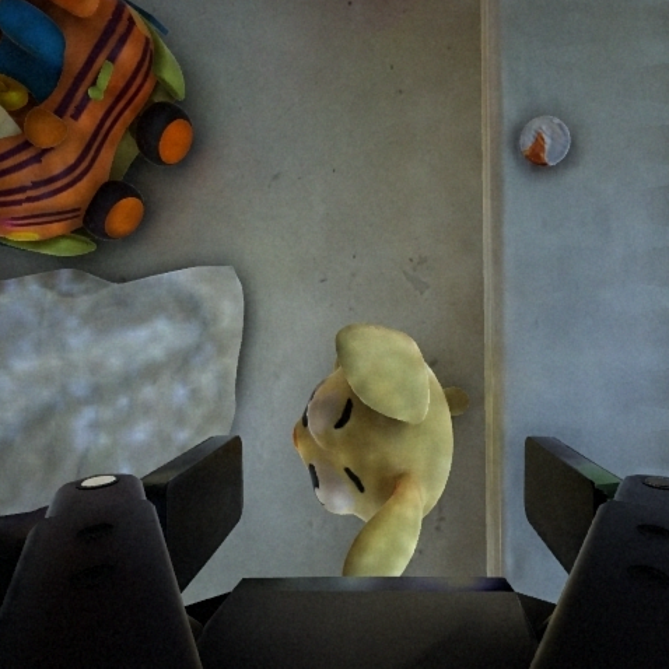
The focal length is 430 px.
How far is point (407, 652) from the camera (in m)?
0.036
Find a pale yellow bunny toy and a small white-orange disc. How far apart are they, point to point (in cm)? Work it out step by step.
Pale yellow bunny toy: at (375, 417), depth ≈ 11.7 cm
Small white-orange disc: at (550, 136), depth ≈ 13.7 cm
Gap in the image plane ≈ 10.2 cm
Depth gap = 13.7 - 11.7 = 2.0 cm
Distance = sqrt(gap in the image plane^2 + depth gap^2) = sqrt(10.2^2 + 2.0^2) = 10.4 cm
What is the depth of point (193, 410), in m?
0.213
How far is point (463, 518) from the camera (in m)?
0.215
